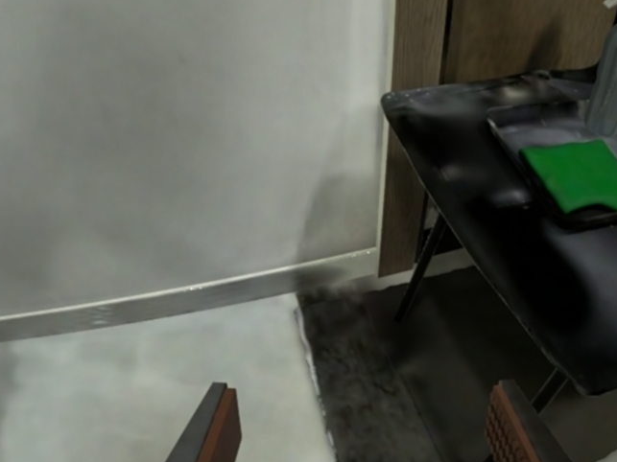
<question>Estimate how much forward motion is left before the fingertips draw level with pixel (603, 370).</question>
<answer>151 millimeters.</answer>
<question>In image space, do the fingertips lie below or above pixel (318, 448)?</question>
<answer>Above.</answer>
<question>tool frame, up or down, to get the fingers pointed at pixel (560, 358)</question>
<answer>Down.</answer>
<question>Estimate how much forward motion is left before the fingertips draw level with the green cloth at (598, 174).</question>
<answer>320 millimeters.</answer>
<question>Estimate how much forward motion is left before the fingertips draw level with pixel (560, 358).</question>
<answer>168 millimeters.</answer>
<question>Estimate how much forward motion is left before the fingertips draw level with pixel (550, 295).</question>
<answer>215 millimeters.</answer>
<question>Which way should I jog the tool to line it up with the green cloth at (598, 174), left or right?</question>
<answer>Right.</answer>
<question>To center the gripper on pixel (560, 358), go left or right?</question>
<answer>Right.</answer>
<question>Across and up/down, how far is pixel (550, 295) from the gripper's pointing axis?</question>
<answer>Right by 161 millimeters / down by 63 millimeters.</answer>
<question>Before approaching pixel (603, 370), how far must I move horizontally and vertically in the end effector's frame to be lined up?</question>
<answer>Right by 186 millimeters / down by 101 millimeters.</answer>
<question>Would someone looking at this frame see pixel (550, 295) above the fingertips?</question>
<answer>Yes.</answer>
